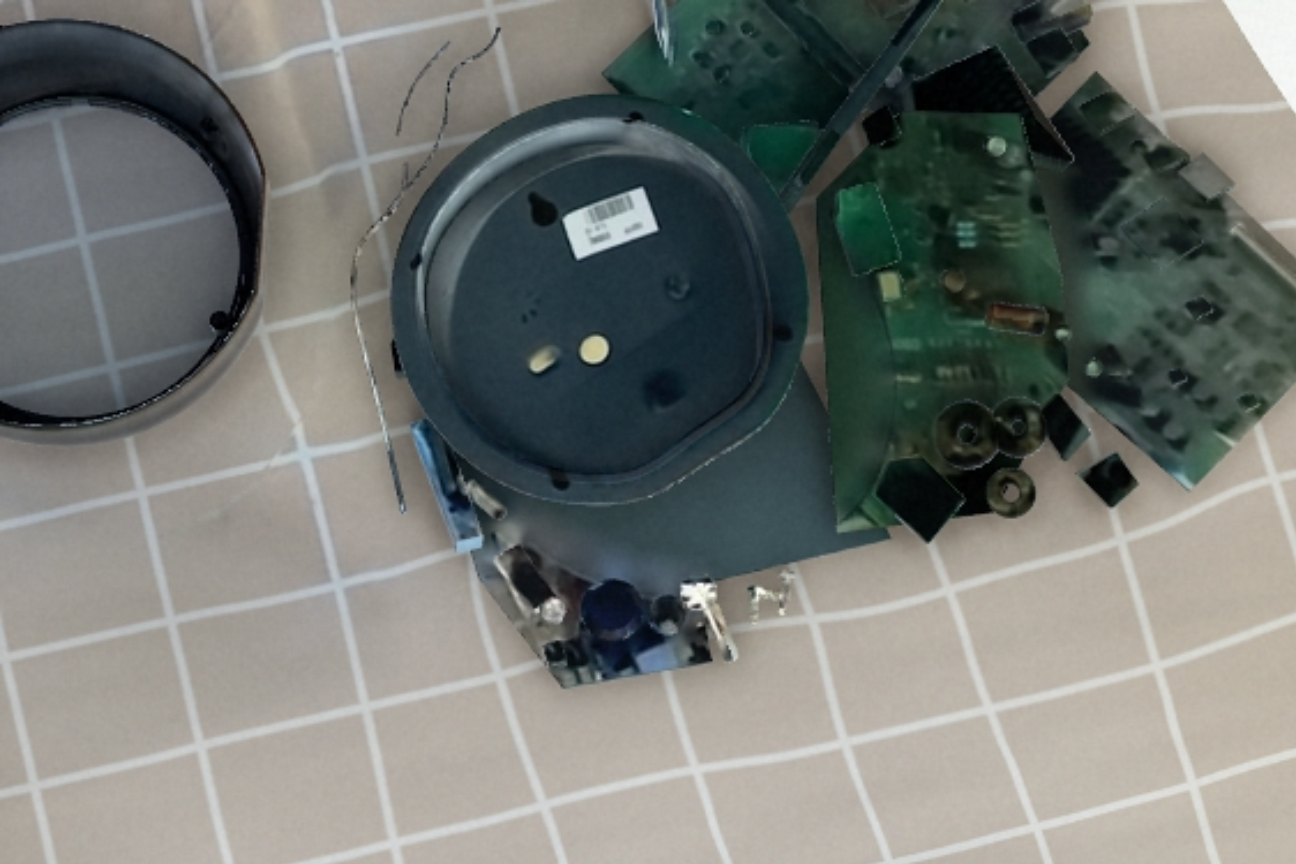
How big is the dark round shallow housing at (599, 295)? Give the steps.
Real size ≈ 13.0 cm
Opposite edges: (422, 407), (772, 188)
Size in the image = √((772 − 422)² + (407 − 188)²) = 413 px
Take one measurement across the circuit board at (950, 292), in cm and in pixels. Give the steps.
Real size ≈ 14.5 cm
Opposite edges: (937, 69), (964, 515)
Size in the image = √((964 − 937)² + (515 − 69)²) = 447 px
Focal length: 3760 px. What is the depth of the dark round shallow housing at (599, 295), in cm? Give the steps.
Distance from the camera = focal length × real size ÷ size in the image = 3760 × 13.0 ÷ 413 = 118.4 cm
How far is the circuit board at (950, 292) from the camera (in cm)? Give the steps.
Distance from the camera = focal length × real size ÷ size in the image = 3760 × 14.5 ÷ 447 = 122.0 cm
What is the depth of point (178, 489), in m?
1.205
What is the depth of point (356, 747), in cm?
118.9
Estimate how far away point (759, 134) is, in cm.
122.0
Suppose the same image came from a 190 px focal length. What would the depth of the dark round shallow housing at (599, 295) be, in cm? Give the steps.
Distance from the camera = focal length × real size ÷ size in the image = 190 × 13.0 ÷ 413 = 6.0 cm
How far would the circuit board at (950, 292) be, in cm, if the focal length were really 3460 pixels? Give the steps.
Distance from the camera = focal length × real size ÷ size in the image = 3460 × 14.5 ÷ 447 = 112.2 cm
